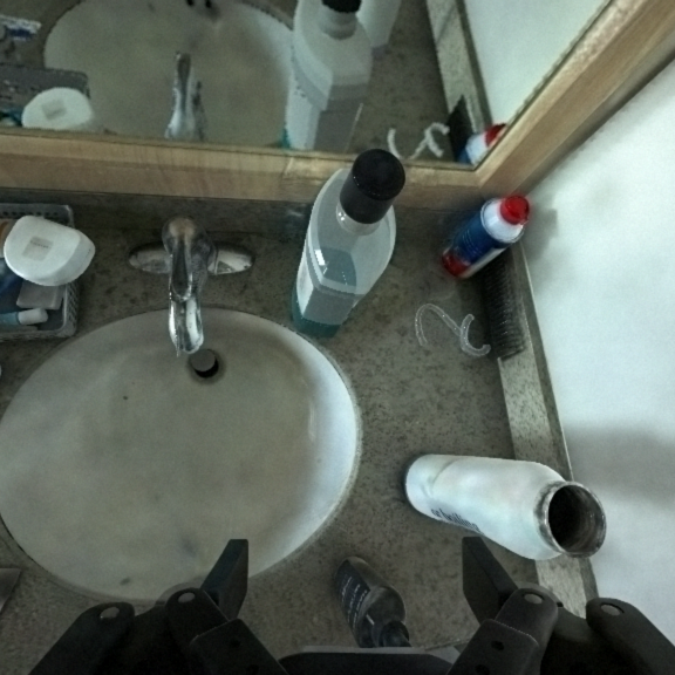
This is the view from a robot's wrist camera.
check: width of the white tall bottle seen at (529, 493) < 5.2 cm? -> No.
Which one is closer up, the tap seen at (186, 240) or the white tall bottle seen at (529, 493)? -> The white tall bottle, it seems.
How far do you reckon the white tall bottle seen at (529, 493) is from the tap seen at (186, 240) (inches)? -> That's roughly 15.7 in.
